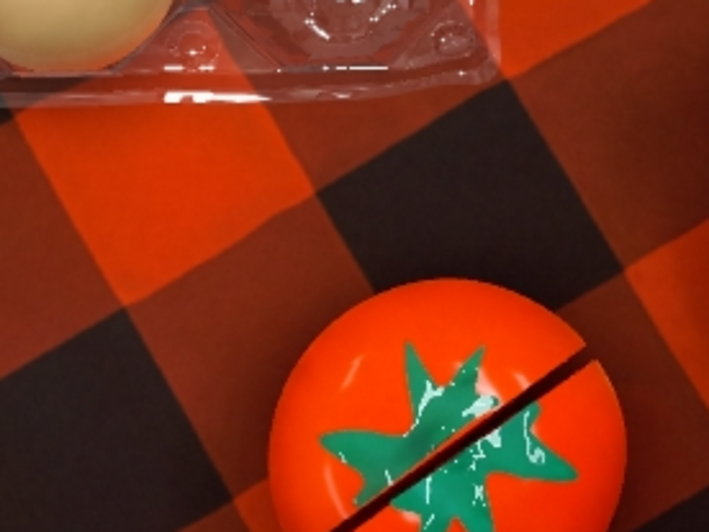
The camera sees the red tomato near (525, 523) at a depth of 62.4 centimeters.
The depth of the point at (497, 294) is 63.5 centimeters.
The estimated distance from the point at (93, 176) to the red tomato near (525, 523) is 11.2 centimeters.
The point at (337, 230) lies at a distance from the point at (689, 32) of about 7.3 centimeters.
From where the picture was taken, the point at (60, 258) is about 68.0 centimeters away.
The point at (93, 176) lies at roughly 68.3 centimeters from the camera.
